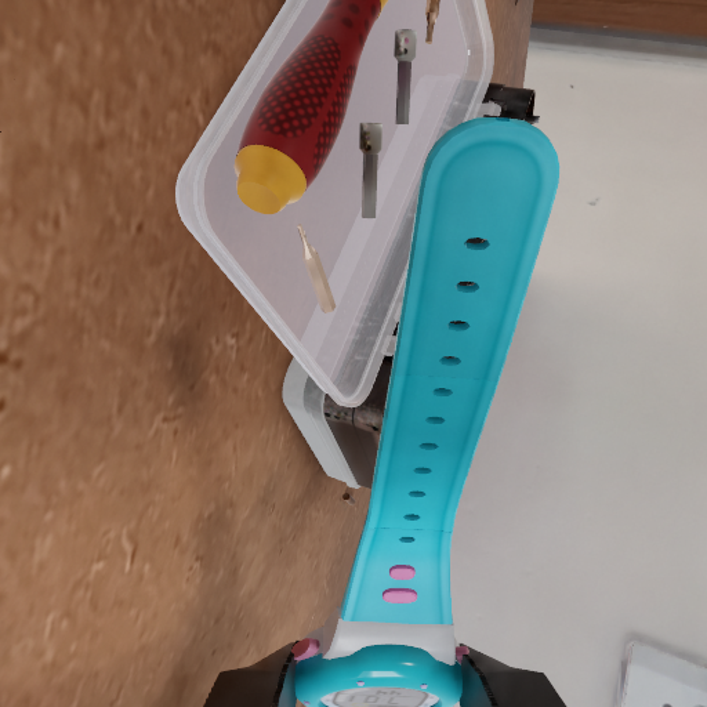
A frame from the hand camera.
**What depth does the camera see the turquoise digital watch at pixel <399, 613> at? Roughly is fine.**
5 in

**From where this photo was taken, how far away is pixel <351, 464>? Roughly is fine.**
10 in

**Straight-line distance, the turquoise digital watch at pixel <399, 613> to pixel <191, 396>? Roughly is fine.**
3 in

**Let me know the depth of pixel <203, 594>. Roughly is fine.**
8 in

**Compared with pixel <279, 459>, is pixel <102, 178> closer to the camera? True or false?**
true

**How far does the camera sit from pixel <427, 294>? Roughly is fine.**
3 in

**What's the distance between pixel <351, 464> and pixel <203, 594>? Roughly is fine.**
3 in

